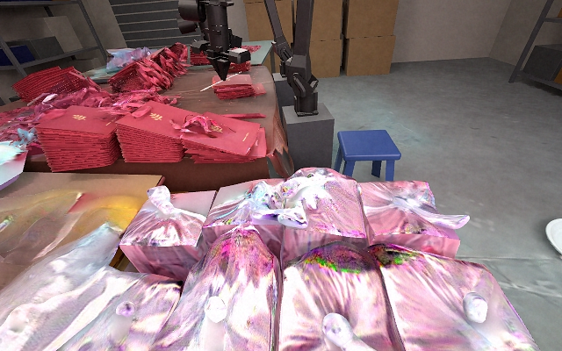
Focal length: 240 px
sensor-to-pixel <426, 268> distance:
334 mm
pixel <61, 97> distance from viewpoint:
838 mm
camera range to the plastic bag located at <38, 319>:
292 mm
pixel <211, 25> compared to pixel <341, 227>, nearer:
pixel <341, 227>
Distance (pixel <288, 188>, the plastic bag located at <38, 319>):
381 mm
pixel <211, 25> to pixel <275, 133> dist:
346 mm
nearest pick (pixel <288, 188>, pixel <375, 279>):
pixel <375, 279>
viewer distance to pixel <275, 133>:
651 mm
